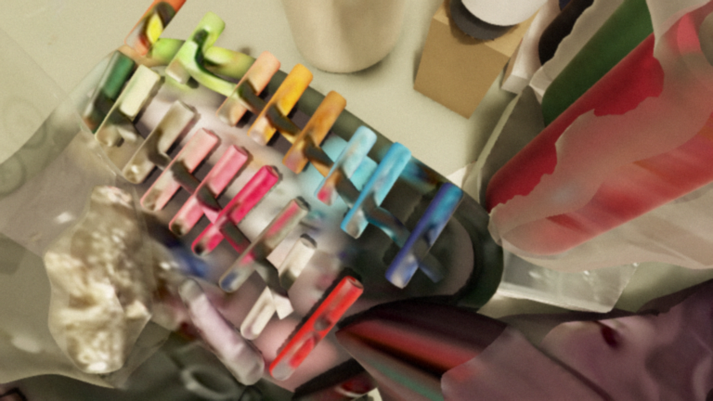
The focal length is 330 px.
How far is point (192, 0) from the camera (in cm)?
24.2
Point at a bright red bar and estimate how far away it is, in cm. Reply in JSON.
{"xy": [287, 362], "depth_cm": 15.4}
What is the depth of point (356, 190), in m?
0.15
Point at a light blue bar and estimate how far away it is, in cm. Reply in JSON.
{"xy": [352, 224], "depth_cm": 14.8}
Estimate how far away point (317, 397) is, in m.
0.15
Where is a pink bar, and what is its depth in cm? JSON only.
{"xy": [184, 216], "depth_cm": 17.3}
